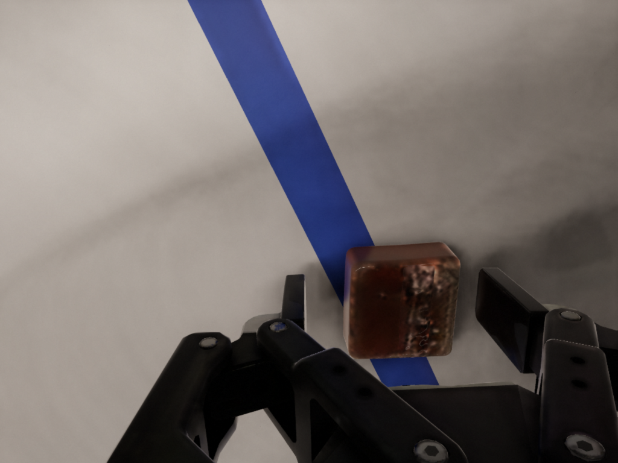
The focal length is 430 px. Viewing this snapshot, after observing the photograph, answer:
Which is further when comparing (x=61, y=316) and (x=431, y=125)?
(x=61, y=316)

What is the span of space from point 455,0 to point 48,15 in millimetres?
146

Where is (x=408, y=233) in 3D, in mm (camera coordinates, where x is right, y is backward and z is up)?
(41, -179, -1)

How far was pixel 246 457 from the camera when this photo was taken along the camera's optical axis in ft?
0.694

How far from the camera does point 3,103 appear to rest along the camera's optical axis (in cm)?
16.1

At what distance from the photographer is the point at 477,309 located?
6.54 inches

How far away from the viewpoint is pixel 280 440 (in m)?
0.209

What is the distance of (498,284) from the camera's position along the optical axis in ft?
0.484

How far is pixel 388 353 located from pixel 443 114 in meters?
0.099

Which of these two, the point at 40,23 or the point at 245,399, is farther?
the point at 40,23

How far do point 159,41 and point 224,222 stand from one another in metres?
0.071

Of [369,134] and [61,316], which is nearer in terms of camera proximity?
[369,134]

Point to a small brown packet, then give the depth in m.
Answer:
(393, 284), 0.168 m

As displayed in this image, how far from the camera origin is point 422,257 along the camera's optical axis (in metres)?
0.168

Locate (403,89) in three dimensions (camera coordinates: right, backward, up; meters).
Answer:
(0.036, -0.162, 0.054)

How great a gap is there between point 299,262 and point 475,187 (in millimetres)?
78

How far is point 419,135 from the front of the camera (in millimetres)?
167

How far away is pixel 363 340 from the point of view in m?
0.177
